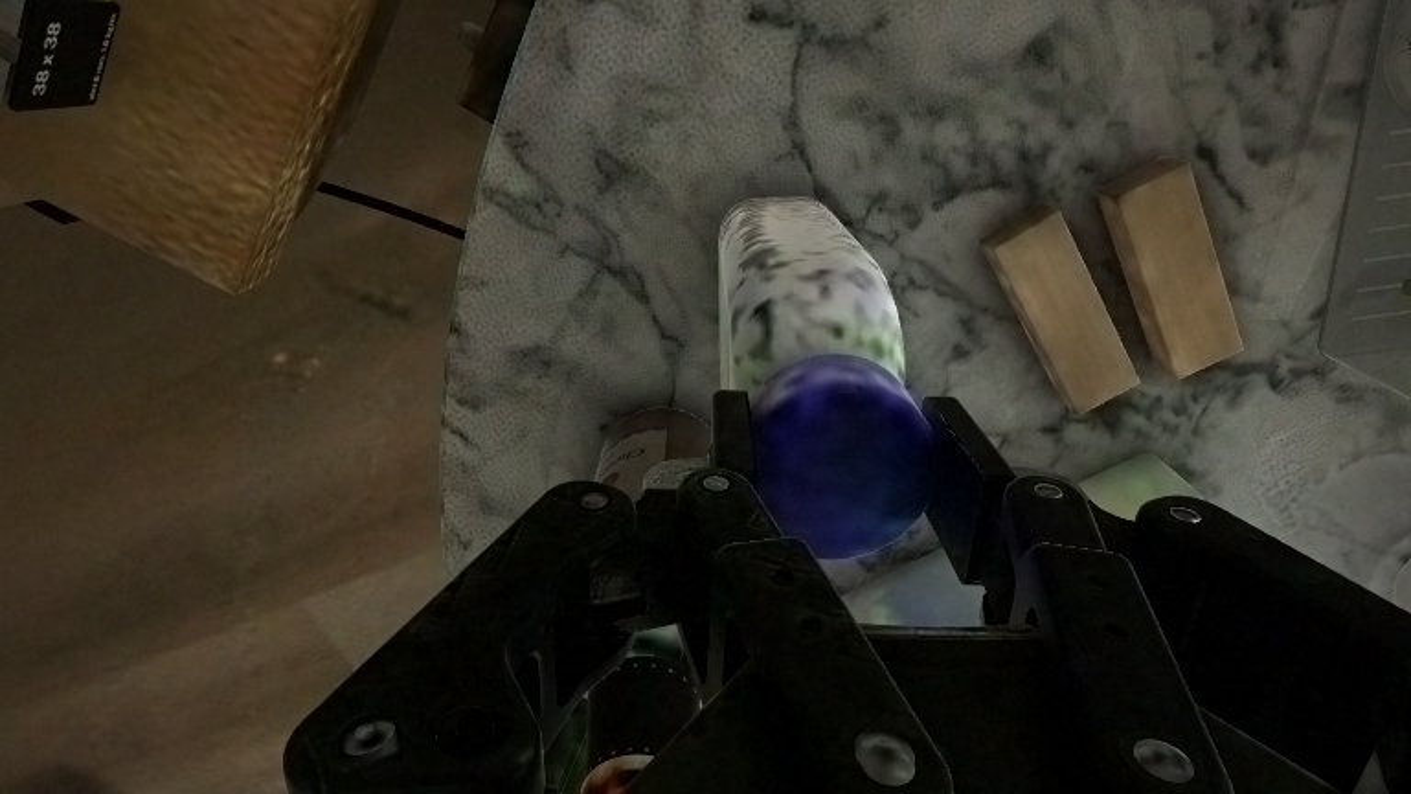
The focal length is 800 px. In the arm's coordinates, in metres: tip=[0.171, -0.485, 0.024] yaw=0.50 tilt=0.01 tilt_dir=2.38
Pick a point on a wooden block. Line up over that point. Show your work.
Wooden block: at (1084, 350)
Spot straight below the gripper: (776, 284)
Error right in the image ≈ 0.112 m
Error up in the image ≈ -0.019 m
Image right, in the arm's axes = (cos(yaw), sin(yaw)) = (cos(0.50), sin(0.50)) = (0.878, 0.479)
Image up, in the arm's axes = (-sin(yaw), cos(yaw)) = (-0.479, 0.878)
Move = error right × image right + error up × image up = 0.112 × (0.878, 0.479) + (-0.019) × (-0.479, 0.878) = (0.107, 0.037) m
New position = tip + move = (0.171, -0.485) + (0.107, 0.037) = (0.278, -0.448) m
Distance to move = √(0.107² + 0.037²) = 0.113 m
Lined up before the move (within 0.02 m)? 0.113 ≥ 0.02, so no
